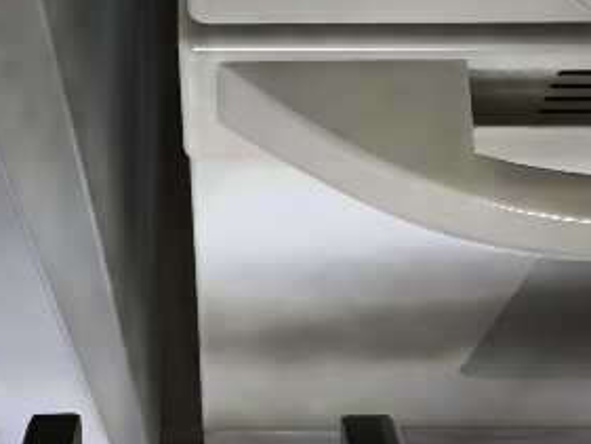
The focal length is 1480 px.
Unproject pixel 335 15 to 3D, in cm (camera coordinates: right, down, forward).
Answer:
(0.9, -4.9, 34.8)

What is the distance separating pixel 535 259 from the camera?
0.552 m

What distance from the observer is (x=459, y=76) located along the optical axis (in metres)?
0.374

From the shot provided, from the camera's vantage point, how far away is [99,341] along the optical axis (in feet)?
1.490

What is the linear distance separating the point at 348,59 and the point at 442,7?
36 mm

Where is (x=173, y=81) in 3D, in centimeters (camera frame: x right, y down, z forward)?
(-10.2, -11.7, 122.5)

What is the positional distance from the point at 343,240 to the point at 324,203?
1.67 inches

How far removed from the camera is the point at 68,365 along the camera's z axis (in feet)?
1.249

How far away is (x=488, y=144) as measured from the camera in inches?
17.03

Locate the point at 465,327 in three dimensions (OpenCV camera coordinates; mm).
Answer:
(74, 46, 648)

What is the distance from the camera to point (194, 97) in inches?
15.54

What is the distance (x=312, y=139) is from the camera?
37.7 cm

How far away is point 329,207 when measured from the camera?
49.0 cm

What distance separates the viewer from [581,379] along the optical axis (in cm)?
75.7
